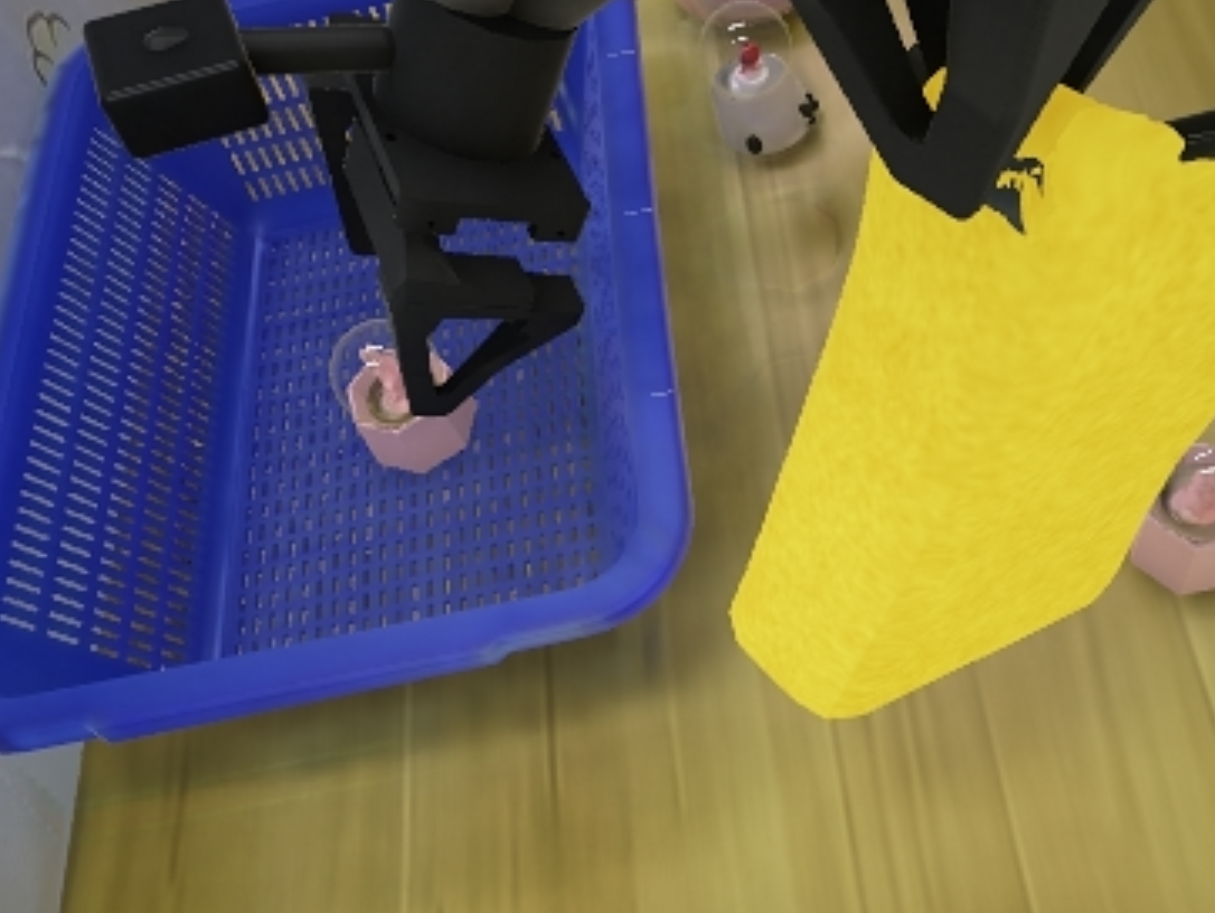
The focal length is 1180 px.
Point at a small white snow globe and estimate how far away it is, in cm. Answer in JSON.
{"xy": [733, 72], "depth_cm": 53.2}
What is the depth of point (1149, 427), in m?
0.226
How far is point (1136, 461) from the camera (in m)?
0.239
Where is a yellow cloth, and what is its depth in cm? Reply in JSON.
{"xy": [1045, 401], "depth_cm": 19.7}
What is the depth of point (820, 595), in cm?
26.0
